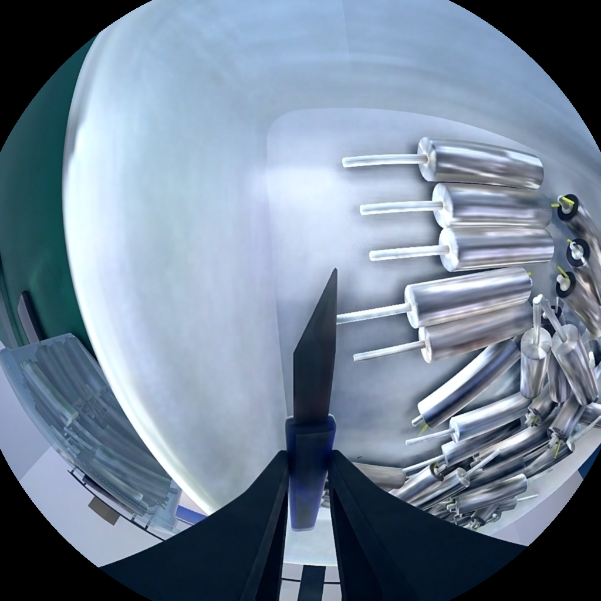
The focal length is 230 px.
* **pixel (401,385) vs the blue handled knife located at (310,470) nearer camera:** the blue handled knife located at (310,470)
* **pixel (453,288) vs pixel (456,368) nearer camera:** pixel (453,288)
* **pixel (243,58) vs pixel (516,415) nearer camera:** pixel (243,58)
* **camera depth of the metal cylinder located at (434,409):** 7.8 cm
